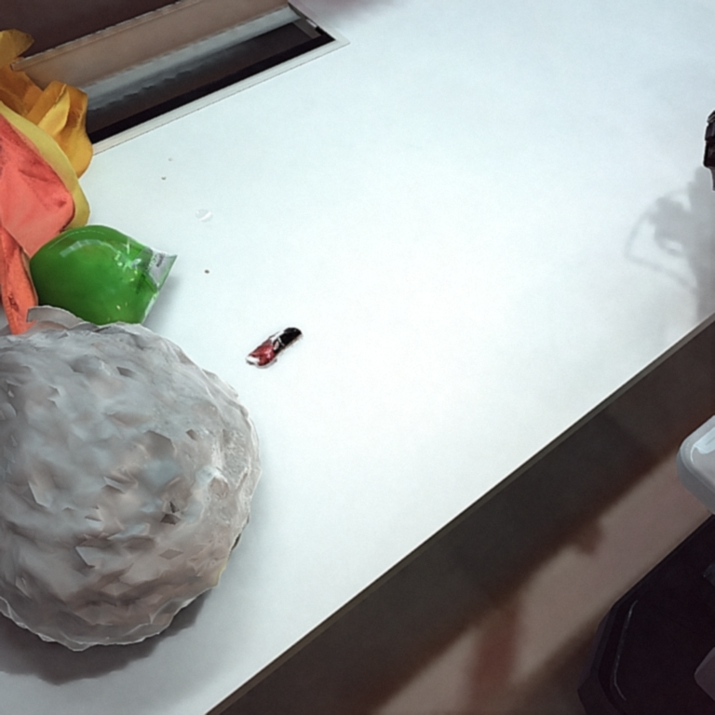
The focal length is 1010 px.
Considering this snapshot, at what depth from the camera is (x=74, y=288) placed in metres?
0.880

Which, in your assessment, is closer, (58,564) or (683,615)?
(58,564)

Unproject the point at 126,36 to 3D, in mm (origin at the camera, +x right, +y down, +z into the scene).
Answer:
(-261, -362, 1142)

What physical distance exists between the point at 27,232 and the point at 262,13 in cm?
49.6

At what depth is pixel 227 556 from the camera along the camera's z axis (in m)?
0.739

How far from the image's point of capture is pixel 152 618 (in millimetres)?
707

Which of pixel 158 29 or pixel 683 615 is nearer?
pixel 158 29

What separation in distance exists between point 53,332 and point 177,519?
0.189 m

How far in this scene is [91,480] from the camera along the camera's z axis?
2.298ft

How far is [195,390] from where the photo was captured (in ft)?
2.530

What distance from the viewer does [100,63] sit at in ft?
3.737

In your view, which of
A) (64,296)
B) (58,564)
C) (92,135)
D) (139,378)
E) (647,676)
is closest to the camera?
(58,564)

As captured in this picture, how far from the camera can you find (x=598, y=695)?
1.440 meters

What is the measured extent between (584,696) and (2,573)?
1039mm

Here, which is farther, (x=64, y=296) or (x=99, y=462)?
(x=64, y=296)

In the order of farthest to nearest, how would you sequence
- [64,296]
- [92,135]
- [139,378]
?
[92,135] → [64,296] → [139,378]

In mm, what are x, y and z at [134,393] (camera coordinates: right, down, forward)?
(-164, 26, 742)

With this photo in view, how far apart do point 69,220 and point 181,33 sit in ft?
1.129

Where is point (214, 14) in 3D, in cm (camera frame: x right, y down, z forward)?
(-17.1, -41.0, 120.9)

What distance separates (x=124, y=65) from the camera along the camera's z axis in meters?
1.163

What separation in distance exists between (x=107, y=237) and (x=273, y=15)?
1.623 feet

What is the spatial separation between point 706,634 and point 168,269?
3.264 ft

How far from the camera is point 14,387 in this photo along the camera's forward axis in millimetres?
737
